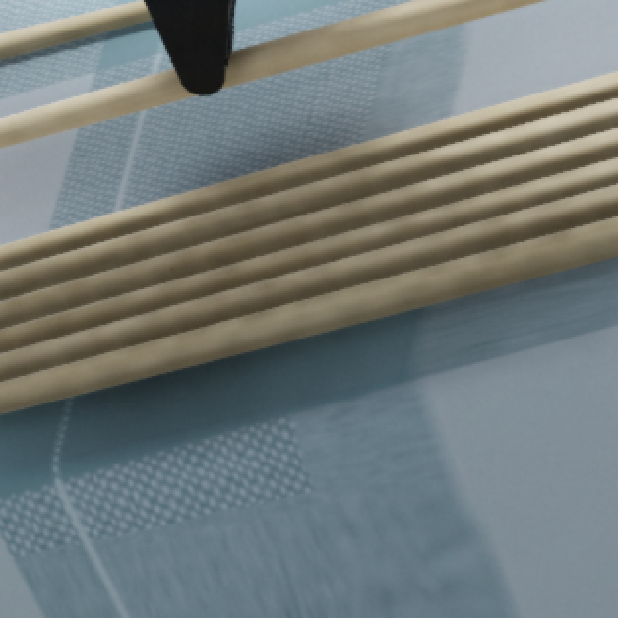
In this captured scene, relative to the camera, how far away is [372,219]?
0.877 m

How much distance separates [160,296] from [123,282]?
0.53 inches

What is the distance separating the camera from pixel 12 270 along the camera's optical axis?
90.6 cm

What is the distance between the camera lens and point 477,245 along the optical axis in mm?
855

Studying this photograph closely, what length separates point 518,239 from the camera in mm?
853

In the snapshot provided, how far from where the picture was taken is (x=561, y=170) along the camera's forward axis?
2.850 feet

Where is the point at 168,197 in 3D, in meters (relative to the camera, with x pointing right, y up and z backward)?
(-0.025, 0.020, -0.909)

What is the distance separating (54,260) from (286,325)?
0.065m

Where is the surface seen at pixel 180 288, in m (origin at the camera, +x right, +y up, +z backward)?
(-0.022, 0.004, -0.877)

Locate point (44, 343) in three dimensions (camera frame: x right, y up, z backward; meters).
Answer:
(-0.045, -0.006, -0.877)

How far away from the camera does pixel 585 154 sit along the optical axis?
2.844 ft

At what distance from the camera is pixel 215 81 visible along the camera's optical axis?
0.903 m

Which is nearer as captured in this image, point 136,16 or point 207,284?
point 207,284

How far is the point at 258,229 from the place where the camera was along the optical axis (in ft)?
2.903

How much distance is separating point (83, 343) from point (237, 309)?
0.092 ft

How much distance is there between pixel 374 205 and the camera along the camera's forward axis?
0.877 metres

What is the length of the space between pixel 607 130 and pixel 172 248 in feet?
0.271

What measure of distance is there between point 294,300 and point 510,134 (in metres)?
0.050

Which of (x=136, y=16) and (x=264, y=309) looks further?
(x=136, y=16)

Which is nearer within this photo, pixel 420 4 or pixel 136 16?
pixel 420 4

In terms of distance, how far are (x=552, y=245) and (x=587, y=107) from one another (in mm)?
46
